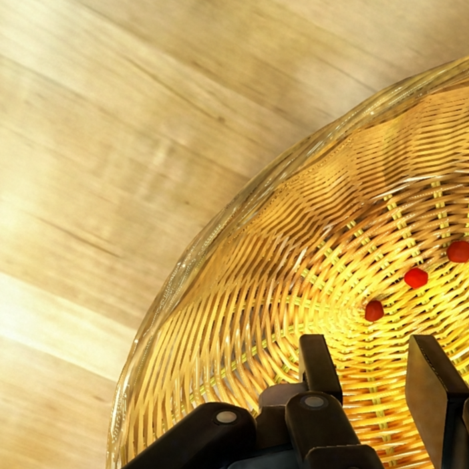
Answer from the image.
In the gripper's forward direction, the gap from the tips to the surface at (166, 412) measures 0.9 inches.
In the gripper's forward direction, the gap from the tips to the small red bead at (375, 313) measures 2.5 inches.
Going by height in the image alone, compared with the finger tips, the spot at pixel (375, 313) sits higher.
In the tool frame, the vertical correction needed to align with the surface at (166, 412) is 1.1 inches down.
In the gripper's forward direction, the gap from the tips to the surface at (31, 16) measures 2.2 inches.
